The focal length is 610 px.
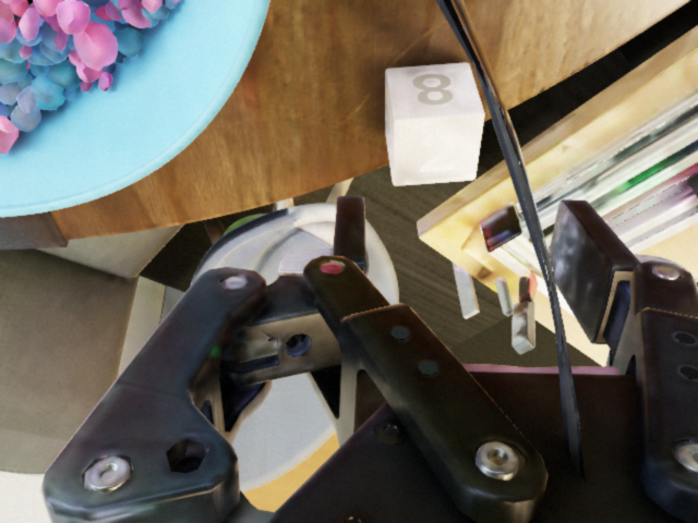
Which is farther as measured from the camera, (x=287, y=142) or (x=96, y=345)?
(x=96, y=345)

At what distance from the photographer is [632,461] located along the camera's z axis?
0.275 feet

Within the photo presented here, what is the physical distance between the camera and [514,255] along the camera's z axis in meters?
0.598

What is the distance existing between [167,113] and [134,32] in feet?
0.088

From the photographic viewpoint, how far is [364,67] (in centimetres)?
21.3

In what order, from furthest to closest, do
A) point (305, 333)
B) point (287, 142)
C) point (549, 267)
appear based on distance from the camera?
point (287, 142) → point (305, 333) → point (549, 267)

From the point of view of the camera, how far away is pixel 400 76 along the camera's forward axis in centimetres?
20.9

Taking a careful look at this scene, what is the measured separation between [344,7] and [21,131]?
0.341 ft

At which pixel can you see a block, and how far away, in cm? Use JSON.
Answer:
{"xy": [450, 112], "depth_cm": 19.5}

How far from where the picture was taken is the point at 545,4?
0.652 ft

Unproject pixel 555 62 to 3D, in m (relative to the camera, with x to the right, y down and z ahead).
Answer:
(0.073, -0.070, 0.216)

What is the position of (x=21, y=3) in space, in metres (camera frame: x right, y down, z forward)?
(-0.081, -0.064, 0.151)

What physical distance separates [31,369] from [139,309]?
2.676 ft

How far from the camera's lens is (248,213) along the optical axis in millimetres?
1786

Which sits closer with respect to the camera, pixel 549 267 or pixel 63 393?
pixel 549 267

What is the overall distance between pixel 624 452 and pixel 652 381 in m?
0.012

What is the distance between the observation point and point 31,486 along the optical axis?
4.825ft

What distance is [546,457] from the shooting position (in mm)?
84
